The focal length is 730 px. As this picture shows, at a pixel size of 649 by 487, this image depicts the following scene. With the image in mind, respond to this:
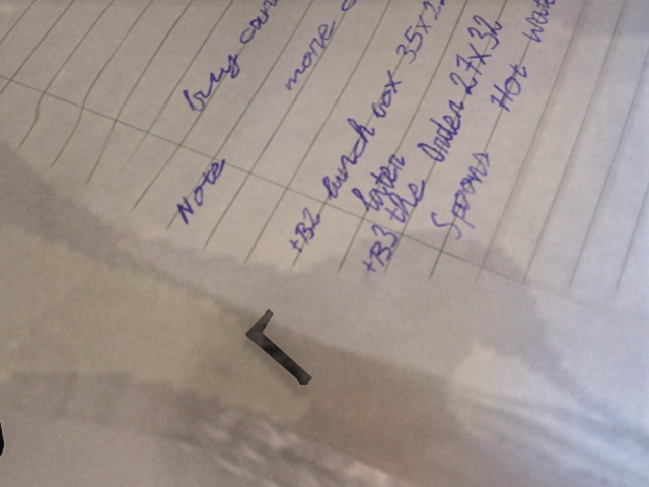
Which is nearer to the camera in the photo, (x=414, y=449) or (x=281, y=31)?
(x=414, y=449)

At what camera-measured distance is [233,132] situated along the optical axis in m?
0.126

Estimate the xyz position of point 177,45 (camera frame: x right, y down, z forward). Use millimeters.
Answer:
(-27, -37, 136)

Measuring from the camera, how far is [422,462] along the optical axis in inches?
4.17

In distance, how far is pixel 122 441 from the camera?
10.8 centimetres

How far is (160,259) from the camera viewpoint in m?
0.116

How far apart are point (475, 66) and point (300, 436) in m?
0.073

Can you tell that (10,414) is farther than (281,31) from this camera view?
No

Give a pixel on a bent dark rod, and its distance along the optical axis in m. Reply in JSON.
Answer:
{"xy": [289, 365], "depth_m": 0.109}

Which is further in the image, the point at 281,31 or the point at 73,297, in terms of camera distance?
the point at 281,31

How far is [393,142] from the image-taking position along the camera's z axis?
12.5 cm

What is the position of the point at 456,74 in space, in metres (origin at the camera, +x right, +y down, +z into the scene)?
(0.024, -0.031, 0.132)

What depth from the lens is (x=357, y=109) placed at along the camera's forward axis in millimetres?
129

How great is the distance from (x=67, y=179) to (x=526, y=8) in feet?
0.299

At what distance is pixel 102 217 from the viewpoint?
12.0 centimetres

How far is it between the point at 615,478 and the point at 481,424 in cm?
2.0

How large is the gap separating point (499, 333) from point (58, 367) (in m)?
0.068

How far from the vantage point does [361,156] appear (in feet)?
0.407
